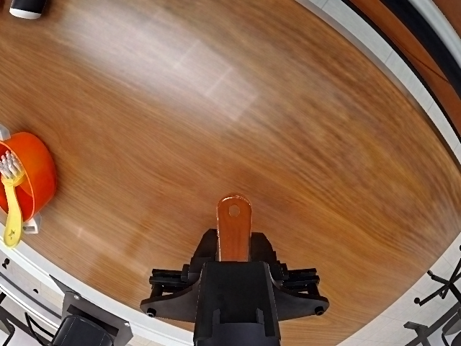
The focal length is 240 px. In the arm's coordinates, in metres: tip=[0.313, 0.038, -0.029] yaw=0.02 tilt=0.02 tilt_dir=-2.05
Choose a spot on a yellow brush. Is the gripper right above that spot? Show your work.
Yellow brush: at (9, 168)
Spot straight below the gripper: (233, 209)
Error right in the picture ~ -0.209 m
Error up in the picture ~ 0.055 m
Picture right, in the arm's axes = (cos(yaw), sin(yaw)) = (cos(0.02), sin(0.02)) = (1.000, 0.020)
Picture up, in the arm's axes = (-sin(yaw), cos(yaw)) = (-0.020, 1.000)
Move = error right * picture right + error up * picture up = -0.209 * (1.000, 0.020) + 0.055 * (-0.020, 1.000) = (-0.210, 0.051) m
Target = tip + move = (0.313, 0.038) + (-0.210, 0.051) = (0.103, 0.089) m
Distance to move = sqrt((-0.210)**2 + 0.051**2) = 0.216 m
Lined up (within 0.02 m)? 0.216 >= 0.02, so no
